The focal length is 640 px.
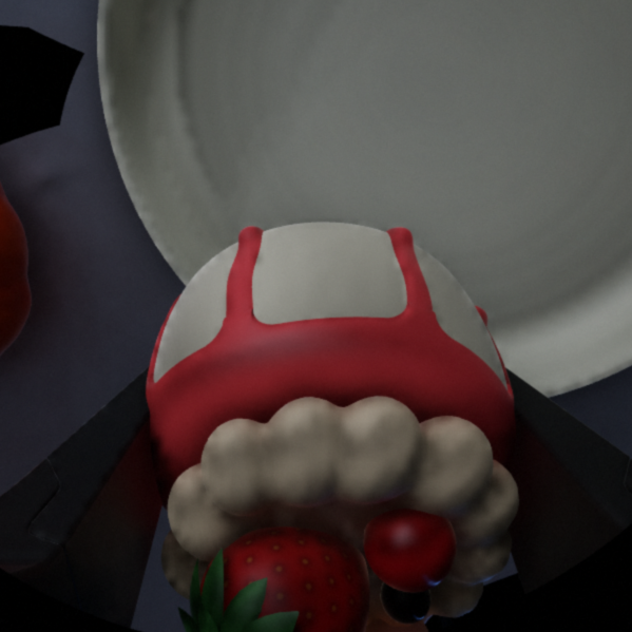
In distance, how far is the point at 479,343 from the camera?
0.346ft

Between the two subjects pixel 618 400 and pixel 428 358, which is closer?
pixel 428 358

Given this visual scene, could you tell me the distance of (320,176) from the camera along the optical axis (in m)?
0.199

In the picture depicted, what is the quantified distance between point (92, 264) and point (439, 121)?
0.395ft

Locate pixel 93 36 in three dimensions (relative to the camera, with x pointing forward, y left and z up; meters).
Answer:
(0.196, 0.070, 0.088)

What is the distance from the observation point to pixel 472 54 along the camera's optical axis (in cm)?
19.3

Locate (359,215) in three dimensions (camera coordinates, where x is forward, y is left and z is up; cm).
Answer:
(20.1, -1.4, 3.2)

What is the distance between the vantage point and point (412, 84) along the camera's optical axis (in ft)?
0.639

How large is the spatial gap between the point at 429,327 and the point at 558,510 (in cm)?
3.2

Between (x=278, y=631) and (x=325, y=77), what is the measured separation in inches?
6.33

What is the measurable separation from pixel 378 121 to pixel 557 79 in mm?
55

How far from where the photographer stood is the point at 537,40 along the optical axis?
0.192 meters

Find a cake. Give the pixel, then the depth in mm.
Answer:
(357, 487), 84 mm

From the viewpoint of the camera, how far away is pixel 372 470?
0.272 feet

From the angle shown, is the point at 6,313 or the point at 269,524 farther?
the point at 6,313

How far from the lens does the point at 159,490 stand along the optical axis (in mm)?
110

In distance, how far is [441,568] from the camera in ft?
0.290

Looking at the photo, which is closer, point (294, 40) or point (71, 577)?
point (71, 577)
